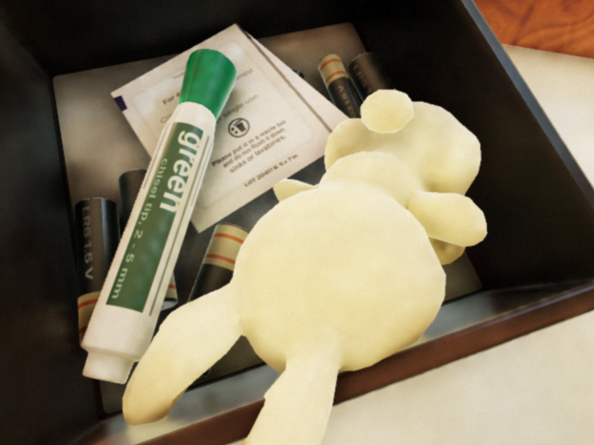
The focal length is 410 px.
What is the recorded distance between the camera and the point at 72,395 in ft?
0.39

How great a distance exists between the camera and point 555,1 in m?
0.19

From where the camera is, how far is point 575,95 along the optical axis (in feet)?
0.66

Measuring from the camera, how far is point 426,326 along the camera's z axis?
0.320 feet

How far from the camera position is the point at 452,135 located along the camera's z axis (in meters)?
0.13

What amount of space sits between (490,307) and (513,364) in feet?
0.16

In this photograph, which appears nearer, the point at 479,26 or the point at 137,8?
the point at 479,26

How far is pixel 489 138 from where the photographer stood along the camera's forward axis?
0.14m

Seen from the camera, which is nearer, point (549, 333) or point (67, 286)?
point (67, 286)

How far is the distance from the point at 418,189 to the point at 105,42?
142 millimetres

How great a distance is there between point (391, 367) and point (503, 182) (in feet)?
0.27

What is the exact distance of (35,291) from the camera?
4.66 inches

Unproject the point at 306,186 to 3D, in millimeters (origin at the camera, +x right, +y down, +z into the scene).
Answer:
(3, -12, 135)

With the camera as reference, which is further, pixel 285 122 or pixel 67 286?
pixel 285 122

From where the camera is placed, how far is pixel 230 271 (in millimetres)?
136

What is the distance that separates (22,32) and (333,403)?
0.17 metres

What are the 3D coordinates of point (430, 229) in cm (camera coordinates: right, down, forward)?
(3.6, 0.2, 11.2)
